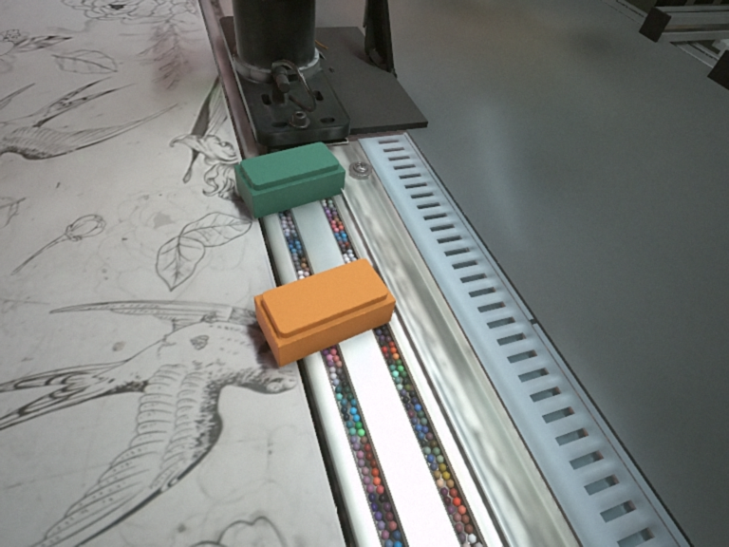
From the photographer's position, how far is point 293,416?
0.672 ft

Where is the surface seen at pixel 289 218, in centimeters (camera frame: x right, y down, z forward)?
(-4.8, -3.5, 28.7)

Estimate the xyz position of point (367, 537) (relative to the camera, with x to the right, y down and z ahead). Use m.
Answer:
(0.001, 0.103, 0.176)

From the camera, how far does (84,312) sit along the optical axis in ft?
0.74

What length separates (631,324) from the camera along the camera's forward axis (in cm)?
25.3

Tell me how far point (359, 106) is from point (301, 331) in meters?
0.22

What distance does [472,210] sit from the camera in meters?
0.30

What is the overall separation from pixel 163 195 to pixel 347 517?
22.1cm

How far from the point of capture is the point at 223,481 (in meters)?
0.18

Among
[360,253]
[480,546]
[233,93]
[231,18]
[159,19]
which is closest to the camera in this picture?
[480,546]

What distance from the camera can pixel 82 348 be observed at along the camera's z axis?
214 mm

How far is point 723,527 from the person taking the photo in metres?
0.19

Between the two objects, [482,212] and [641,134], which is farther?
[641,134]

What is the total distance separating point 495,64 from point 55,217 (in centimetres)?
40.9

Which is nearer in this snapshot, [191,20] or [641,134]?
[641,134]

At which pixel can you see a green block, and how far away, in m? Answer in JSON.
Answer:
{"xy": [267, 173], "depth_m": 0.275}

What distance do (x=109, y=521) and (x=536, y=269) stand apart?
0.25 meters

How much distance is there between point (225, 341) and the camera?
0.740 feet

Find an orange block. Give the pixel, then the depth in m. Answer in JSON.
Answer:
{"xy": [340, 301], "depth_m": 0.218}
